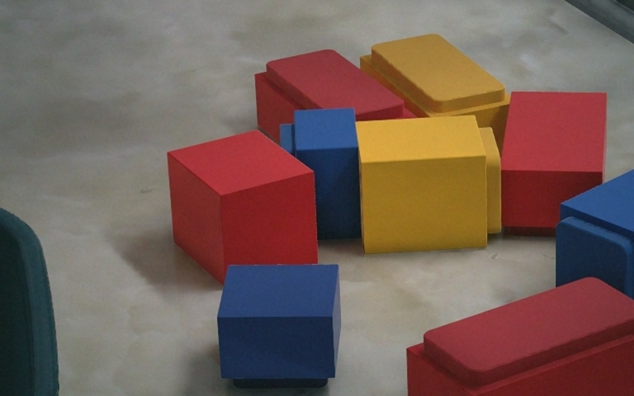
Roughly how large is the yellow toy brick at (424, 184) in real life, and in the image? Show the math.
Actual size ≈ 4.4 cm
Opposite edges: (359, 188), (500, 180)
Size in the image = √((500 − 359)² + (188 − 180)²) = 141 px
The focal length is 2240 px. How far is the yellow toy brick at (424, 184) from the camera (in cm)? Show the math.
Depth = focal length × actual size ÷ size in the image = 2240 × 4.4 ÷ 141 = 69.9 cm
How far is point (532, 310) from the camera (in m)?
0.607
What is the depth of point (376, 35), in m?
0.868
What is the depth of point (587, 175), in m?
0.687
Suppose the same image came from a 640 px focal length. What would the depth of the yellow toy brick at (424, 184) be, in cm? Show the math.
Depth = focal length × actual size ÷ size in the image = 640 × 4.4 ÷ 141 = 20.0 cm
